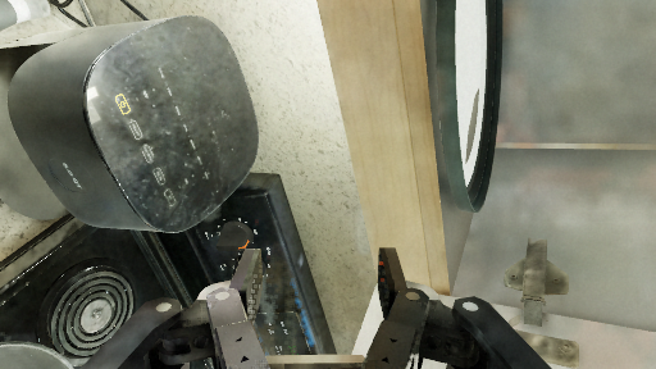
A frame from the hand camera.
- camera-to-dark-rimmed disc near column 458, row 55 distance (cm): 35.1
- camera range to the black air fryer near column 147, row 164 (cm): 52.2
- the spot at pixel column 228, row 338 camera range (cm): 12.6
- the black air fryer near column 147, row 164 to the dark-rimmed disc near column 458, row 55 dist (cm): 37.3
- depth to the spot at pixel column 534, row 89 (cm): 52.6
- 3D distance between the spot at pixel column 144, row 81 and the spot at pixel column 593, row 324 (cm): 50.7
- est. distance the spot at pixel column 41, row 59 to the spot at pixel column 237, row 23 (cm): 25.8
